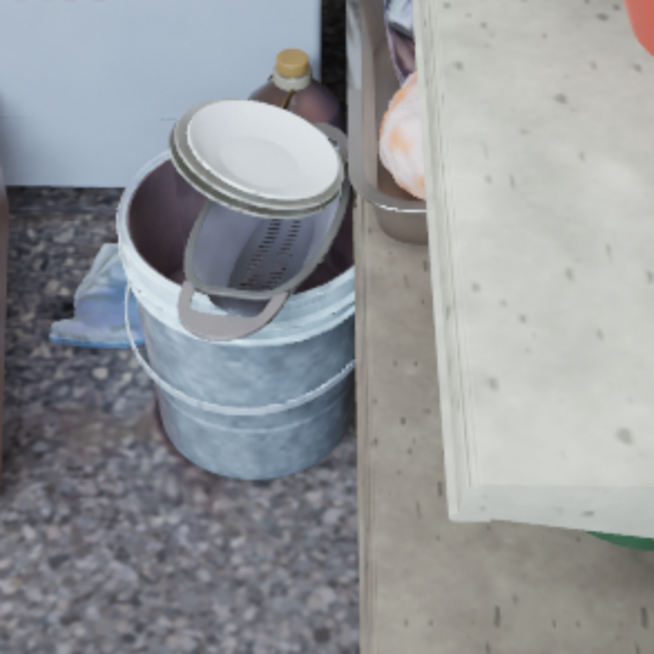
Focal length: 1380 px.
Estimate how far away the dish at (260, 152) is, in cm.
153.8
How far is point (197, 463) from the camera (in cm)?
175.9
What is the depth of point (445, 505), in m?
1.197
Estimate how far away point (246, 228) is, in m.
1.583
